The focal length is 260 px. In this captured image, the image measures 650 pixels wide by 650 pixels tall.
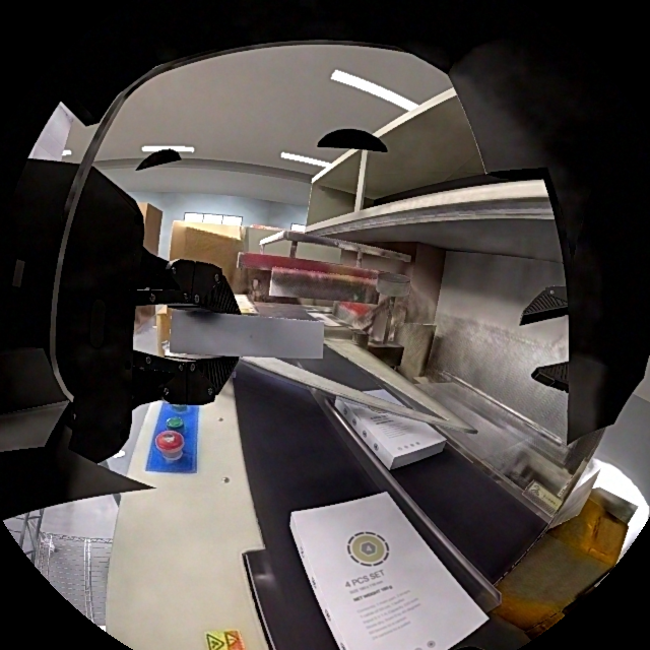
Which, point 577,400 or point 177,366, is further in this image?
point 177,366

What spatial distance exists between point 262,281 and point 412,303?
95.9cm

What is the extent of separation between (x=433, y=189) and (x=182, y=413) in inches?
48.47

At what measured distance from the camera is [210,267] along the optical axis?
0.146m

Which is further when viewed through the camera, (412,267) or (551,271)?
(412,267)

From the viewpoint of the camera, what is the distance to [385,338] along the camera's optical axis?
2.526ft

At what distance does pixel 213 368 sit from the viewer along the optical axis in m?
0.157

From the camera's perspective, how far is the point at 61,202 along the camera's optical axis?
0.033 m

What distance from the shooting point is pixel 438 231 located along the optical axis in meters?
0.629

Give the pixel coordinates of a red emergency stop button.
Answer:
(171, 437)

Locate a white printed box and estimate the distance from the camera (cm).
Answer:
[384,575], 14.5 cm

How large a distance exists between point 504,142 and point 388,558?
27.5 cm

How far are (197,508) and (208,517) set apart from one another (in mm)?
18

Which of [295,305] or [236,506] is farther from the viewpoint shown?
[295,305]

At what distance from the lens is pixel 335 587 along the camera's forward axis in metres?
0.133

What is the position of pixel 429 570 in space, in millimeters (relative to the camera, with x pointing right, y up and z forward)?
(94, -221, 146)

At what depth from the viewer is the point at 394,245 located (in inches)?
39.99

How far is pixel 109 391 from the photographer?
0.181ft

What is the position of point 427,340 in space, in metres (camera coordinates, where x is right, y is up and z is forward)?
(0.418, -0.064, 1.008)
